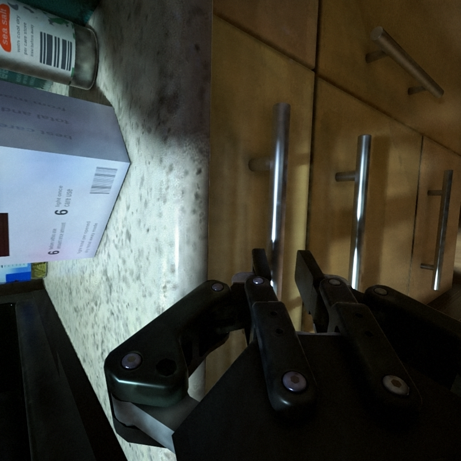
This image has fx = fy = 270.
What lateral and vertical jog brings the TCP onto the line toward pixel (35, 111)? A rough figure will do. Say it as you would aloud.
Fourteen centimetres left / nine centimetres up
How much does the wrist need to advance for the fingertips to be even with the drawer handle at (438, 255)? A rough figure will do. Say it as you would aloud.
Twenty-seven centimetres
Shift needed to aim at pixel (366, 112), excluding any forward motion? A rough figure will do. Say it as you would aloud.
Twelve centimetres right / ten centimetres up
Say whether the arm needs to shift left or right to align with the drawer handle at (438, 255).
Right
